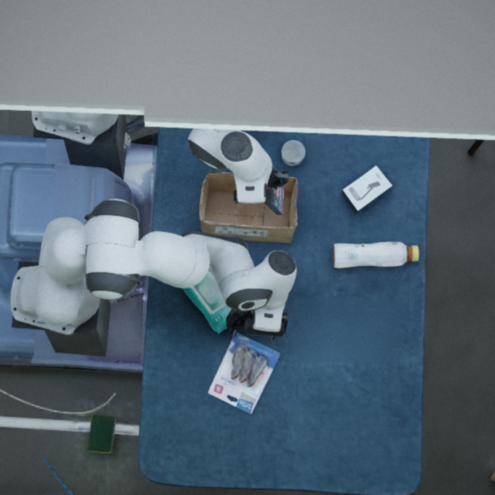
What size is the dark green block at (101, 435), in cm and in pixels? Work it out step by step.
True size ~ 10.6 cm
Edge pixels: (100, 452), (104, 415)
Size in pixels = sqrt((104 - 100)**2 + (452 - 415)**2) = 37 px
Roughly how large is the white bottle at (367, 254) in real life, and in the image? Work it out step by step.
True size ~ 20.4 cm
Edge pixels: (332, 256), (412, 253)
Size in pixels = sqrt((412 - 332)**2 + (256 - 253)**2) = 80 px
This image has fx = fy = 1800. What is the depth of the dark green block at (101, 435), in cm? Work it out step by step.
Depth = focal length * true size / size in pixels = 1800 * 10.6 / 37 = 515.7 cm
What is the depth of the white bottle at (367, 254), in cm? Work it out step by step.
Depth = focal length * true size / size in pixels = 1800 * 20.4 / 80 = 459.0 cm
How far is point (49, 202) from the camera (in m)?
4.567
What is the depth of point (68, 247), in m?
3.923
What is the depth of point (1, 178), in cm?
465.7
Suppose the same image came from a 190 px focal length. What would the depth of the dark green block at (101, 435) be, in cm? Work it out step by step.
Depth = focal length * true size / size in pixels = 190 * 10.6 / 37 = 54.4 cm
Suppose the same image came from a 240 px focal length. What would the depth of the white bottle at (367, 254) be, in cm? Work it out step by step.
Depth = focal length * true size / size in pixels = 240 * 20.4 / 80 = 61.2 cm
